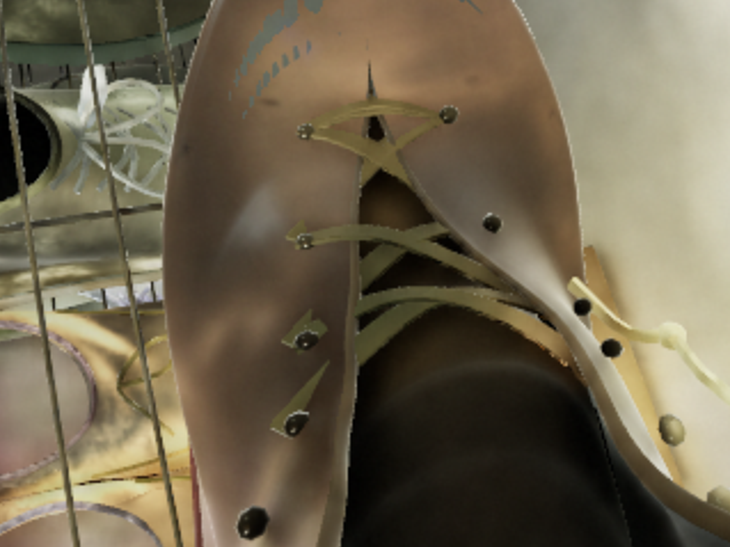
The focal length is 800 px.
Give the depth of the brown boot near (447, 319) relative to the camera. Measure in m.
0.161 m, roughly.

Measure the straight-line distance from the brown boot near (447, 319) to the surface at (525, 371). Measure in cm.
Best guess: 1.8 cm.

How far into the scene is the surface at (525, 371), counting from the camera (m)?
Close to 0.151 m.

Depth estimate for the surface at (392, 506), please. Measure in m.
The depth is 0.132 m.

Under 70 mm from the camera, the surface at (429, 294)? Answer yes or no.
no

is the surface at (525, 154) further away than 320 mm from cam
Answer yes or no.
no

